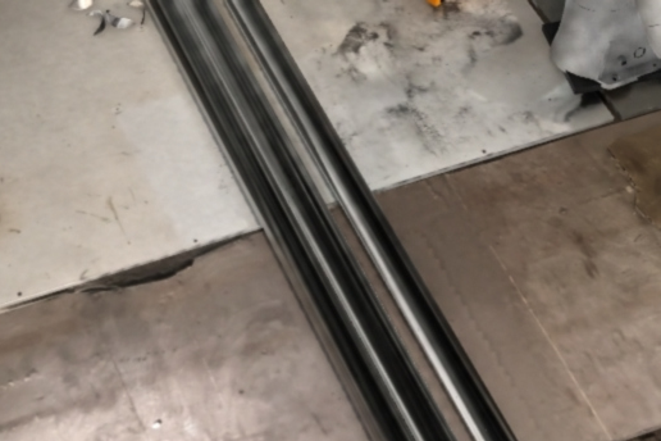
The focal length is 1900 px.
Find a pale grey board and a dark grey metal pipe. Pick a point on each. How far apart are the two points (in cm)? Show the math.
Pale grey board: at (651, 100), depth ≈ 322.1 cm
Dark grey metal pipe: at (388, 440), depth ≈ 272.0 cm
Offset across the image ≈ 72.4 cm
Depth offset = 322.1 - 272.0 = 50.1 cm
Straight-line distance = √(offset across the image² + depth offset²) = √(72.4² + 50.1²) = 88.0 cm
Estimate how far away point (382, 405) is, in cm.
275.5
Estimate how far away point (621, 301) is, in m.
2.938
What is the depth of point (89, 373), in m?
2.876
